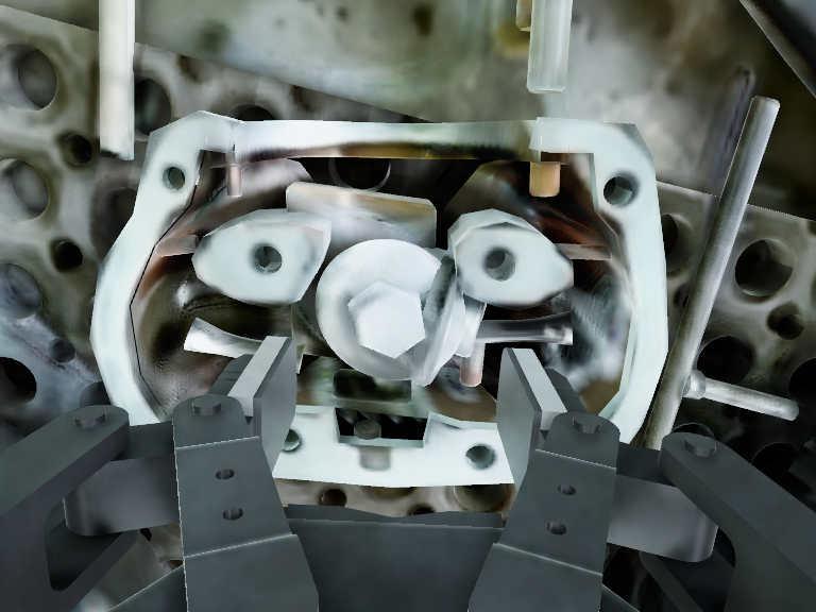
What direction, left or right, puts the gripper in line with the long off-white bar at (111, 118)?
Left.
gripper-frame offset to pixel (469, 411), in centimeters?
Right: 2.1 cm; down: 2.0 cm; forward: 2.4 cm.
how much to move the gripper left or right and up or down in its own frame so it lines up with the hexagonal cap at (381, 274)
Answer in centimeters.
Left: 0.4 cm; up: 2.5 cm.
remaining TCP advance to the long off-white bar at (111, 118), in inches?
2.2 in.
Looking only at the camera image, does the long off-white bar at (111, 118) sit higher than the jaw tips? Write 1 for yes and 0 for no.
1.
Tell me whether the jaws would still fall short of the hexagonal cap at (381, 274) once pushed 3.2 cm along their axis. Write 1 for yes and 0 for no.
0
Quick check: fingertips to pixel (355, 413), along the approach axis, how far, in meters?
0.048 m.
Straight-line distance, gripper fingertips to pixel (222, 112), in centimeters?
10.4 cm.
